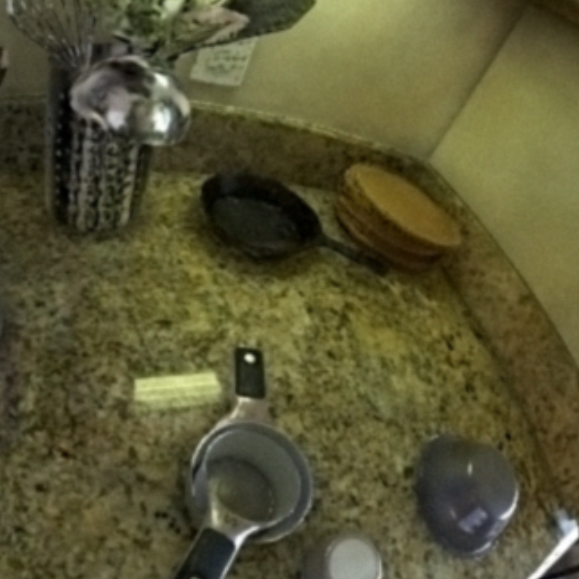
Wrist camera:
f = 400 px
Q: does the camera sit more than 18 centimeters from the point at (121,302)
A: Yes.
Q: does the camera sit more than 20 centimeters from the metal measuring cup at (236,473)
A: Yes.
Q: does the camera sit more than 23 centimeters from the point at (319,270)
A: Yes.
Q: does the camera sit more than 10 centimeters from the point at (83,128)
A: Yes.
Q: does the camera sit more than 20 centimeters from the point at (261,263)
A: Yes.
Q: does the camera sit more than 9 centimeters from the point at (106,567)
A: Yes.
